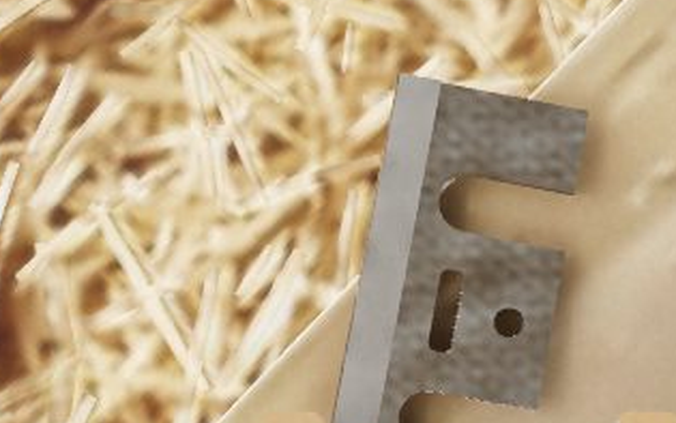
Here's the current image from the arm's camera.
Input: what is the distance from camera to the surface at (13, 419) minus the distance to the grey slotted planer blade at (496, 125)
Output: about 2.4 inches
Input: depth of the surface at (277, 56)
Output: about 9.2 inches
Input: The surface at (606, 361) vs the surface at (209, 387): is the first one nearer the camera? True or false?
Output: true
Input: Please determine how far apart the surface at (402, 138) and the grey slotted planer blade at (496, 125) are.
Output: about 0.5 inches
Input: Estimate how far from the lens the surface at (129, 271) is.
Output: about 8.9 inches
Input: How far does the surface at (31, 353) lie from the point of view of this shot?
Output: about 9.0 inches
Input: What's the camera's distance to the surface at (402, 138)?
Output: about 6.4 inches
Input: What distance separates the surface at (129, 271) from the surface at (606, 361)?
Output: about 3.8 inches
